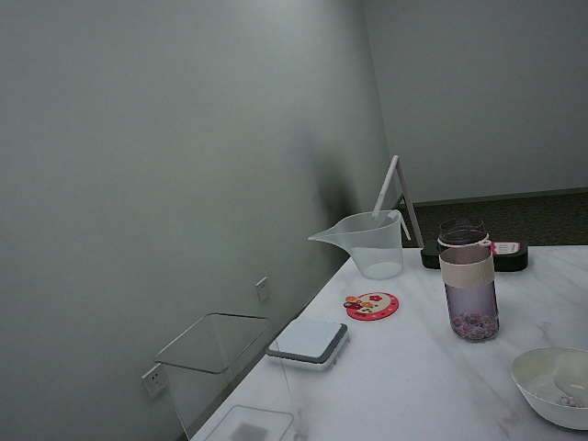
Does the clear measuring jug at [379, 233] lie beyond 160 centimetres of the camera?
no
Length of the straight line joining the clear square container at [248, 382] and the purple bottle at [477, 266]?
39.0 centimetres
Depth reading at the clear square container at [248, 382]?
48.7 centimetres
